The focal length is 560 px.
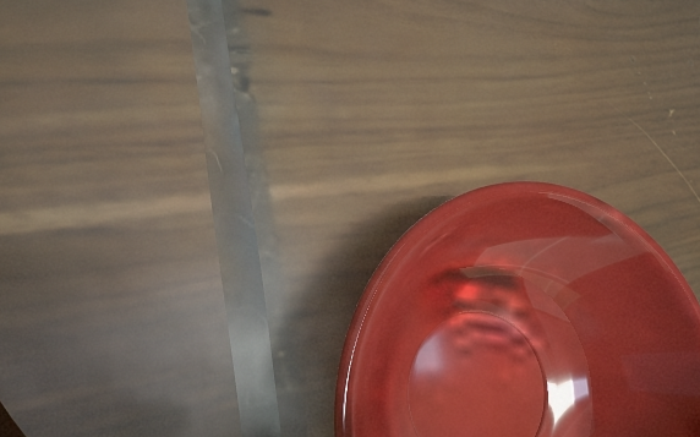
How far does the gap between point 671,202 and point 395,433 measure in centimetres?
20.1

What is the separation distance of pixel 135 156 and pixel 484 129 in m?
0.161

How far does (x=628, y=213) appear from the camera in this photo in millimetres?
295

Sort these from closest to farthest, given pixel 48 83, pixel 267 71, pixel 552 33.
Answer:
pixel 48 83
pixel 267 71
pixel 552 33

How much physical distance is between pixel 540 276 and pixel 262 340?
4.95 inches

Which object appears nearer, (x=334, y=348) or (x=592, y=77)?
(x=334, y=348)

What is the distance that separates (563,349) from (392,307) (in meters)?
0.090

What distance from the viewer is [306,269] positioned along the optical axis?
0.234 m

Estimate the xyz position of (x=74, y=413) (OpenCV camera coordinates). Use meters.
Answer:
(-0.096, 0.068, 0.197)

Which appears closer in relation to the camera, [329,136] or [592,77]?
[329,136]

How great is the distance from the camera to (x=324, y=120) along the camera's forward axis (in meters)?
0.249

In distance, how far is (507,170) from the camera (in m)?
0.275

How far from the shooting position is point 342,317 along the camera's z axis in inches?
9.24

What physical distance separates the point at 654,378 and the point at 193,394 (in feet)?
0.623

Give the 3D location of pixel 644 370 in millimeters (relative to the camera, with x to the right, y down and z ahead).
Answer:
(127, 65, 243)

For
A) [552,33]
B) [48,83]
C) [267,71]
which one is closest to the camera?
[48,83]

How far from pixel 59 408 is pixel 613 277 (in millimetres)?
221

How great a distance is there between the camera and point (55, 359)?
19.9 cm

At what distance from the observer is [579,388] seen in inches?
10.05

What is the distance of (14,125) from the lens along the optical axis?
0.208 metres

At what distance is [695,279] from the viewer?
0.991ft

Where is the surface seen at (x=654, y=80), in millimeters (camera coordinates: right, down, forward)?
(175, -79, 320)

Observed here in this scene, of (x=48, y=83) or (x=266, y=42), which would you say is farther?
(x=266, y=42)
